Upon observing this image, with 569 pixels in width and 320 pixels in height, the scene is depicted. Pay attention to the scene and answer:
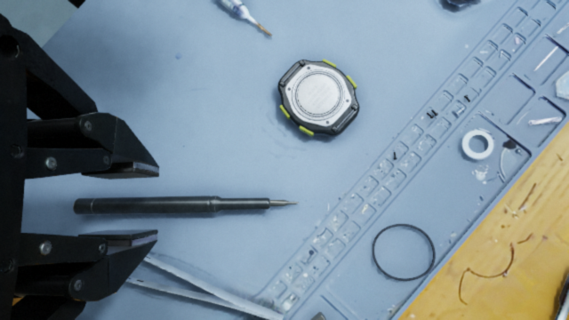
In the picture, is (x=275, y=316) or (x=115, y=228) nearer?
(x=275, y=316)

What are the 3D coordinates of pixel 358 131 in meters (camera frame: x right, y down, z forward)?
(0.044, -0.017, 0.193)

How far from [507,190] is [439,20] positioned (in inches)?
4.23

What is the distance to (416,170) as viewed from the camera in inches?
7.34

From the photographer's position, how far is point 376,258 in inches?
7.21

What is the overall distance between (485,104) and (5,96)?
21.3cm

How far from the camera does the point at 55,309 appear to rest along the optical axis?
10.3 centimetres

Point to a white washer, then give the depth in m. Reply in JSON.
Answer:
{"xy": [474, 156], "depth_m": 0.181}

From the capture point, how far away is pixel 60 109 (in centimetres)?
11.5

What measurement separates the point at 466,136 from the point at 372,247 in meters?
0.083

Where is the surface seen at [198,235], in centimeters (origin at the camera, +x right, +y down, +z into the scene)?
(-5.2, 4.5, 19.5)

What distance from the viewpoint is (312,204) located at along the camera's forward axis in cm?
19.0

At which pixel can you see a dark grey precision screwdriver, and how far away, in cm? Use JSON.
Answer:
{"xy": [78, 207], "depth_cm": 19.3}

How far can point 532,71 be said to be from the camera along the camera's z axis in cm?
18.7

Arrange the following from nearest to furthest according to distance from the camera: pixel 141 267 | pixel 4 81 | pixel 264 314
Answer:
pixel 4 81 → pixel 264 314 → pixel 141 267

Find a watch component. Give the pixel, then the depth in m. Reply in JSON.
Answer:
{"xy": [332, 98], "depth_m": 0.185}

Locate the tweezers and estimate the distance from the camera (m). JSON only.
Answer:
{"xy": [258, 311], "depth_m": 0.176}

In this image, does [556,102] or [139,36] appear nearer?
[556,102]

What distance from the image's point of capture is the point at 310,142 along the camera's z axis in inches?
7.67

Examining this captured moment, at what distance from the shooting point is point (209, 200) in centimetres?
18.7

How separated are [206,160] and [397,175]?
4.52 inches
